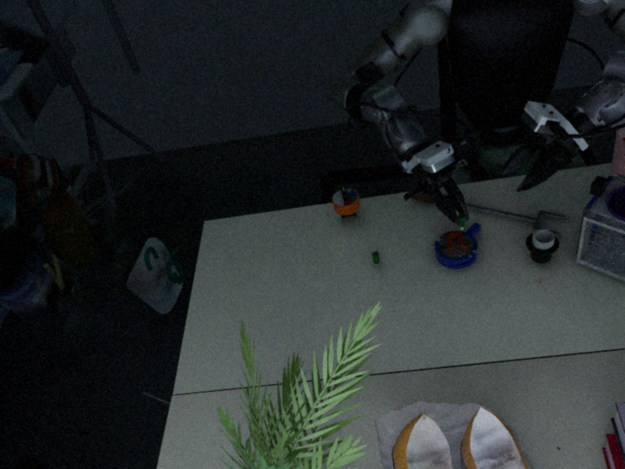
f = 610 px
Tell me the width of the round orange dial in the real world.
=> 1.9 in, roughly.
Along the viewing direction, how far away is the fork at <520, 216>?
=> The depth is 41.1 in.
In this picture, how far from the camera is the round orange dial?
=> Maybe 43.2 in.
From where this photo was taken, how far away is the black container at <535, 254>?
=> Looks like 38.2 in.
